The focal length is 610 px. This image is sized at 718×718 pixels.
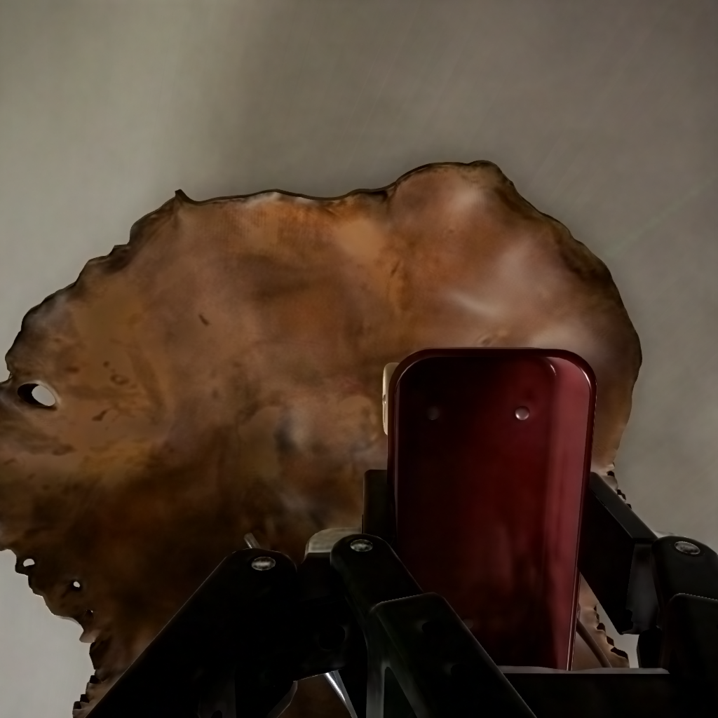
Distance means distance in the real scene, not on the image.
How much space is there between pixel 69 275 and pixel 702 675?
0.806 ft

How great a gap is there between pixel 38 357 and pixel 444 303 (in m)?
0.14

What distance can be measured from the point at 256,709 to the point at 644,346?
213 millimetres

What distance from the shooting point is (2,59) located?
22.9 centimetres

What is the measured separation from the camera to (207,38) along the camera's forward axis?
0.23 meters

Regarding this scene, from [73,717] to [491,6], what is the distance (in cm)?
31.5

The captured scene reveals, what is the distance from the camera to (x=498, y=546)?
171 mm

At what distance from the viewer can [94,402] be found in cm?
21.3

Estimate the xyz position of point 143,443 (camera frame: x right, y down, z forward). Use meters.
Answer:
(-0.081, 0.032, 0.229)

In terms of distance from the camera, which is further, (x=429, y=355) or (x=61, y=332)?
(x=61, y=332)

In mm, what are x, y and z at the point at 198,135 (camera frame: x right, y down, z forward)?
(-62, -86, 235)

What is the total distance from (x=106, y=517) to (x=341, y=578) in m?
0.16

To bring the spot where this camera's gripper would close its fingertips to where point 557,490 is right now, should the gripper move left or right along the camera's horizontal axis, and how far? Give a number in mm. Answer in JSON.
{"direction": "right", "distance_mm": 21}

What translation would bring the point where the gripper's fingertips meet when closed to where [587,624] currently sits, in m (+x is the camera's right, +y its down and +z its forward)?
(0.058, 0.066, 0.074)

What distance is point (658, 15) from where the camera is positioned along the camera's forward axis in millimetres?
226

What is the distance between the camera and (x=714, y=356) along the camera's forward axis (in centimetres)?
25.7

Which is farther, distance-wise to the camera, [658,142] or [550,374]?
[658,142]

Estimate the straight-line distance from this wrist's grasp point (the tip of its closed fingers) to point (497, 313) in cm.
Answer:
8.3

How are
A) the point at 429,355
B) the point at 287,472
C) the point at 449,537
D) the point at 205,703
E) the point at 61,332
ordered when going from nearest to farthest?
the point at 205,703 → the point at 429,355 → the point at 449,537 → the point at 61,332 → the point at 287,472

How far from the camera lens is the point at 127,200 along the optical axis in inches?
9.48

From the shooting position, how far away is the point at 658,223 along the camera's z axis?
0.24 metres

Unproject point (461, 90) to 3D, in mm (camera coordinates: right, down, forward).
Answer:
(39, -102, 232)

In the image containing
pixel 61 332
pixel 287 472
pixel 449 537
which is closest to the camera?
pixel 449 537

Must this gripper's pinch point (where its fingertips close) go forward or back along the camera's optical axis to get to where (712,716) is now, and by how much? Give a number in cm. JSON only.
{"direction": "back", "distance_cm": 9.2}

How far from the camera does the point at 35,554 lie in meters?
0.22

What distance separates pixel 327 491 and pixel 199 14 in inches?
7.62
